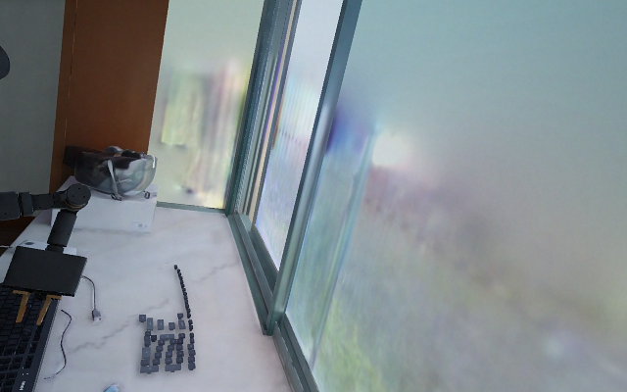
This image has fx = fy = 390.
the spot at pixel (403,171) depth:
0.634 metres
the spot at pixel (98,173) z distance from camera:
1.403 metres
distant one of the spot at pixel (119,167), the spot at pixel (13,370):
the spot at pixel (119,167)
depth of the spot at pixel (349,333):
0.728 metres
the spot at pixel (343,275) depth value:
0.780 metres
